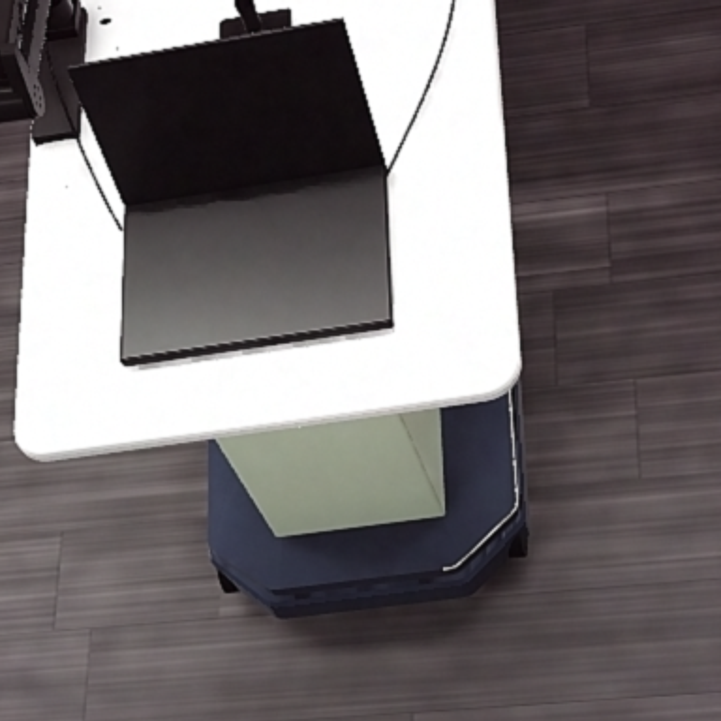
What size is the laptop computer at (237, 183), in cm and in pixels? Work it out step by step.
Actual span ≈ 41.1 cm
Opposite edges: (212, 39), (266, 347)
Apparent span = sqrt((266 - 212)^2 + (347 - 39)^2) = 313 px
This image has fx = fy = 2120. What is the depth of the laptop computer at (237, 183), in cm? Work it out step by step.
Depth = focal length * actual span / apparent span = 2120 * 41.1 / 313 = 278.4 cm
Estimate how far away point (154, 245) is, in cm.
294.8
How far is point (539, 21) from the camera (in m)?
3.951
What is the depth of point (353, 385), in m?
2.790
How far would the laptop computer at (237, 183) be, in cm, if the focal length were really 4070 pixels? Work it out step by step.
Depth = focal length * actual span / apparent span = 4070 * 41.1 / 313 = 534.4 cm
